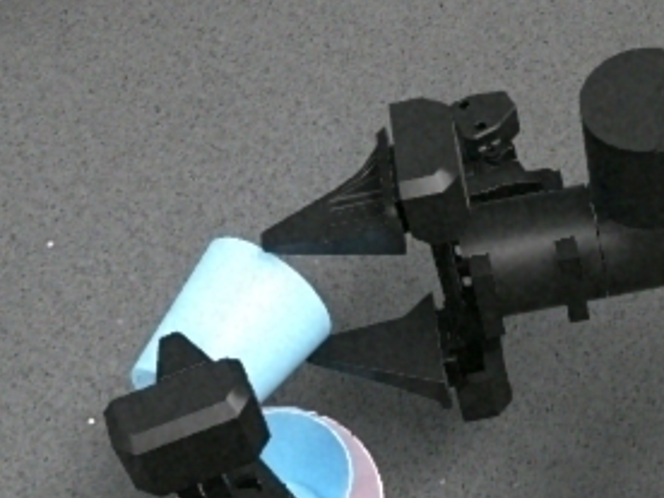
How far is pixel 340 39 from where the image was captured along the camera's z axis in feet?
3.657

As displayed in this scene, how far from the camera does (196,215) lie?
1.034m

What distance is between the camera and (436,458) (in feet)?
3.114

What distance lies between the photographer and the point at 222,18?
1122mm

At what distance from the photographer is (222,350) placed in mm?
739

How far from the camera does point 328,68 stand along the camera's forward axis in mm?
1101

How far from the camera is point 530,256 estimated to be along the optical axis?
0.740 m

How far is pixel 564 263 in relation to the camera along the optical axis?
0.732m

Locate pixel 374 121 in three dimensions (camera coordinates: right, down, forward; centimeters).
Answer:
(2.9, -8.8, 107.8)

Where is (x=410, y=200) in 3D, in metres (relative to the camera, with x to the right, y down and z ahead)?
(0.034, -0.021, 0.690)

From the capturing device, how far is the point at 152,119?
107.4 centimetres
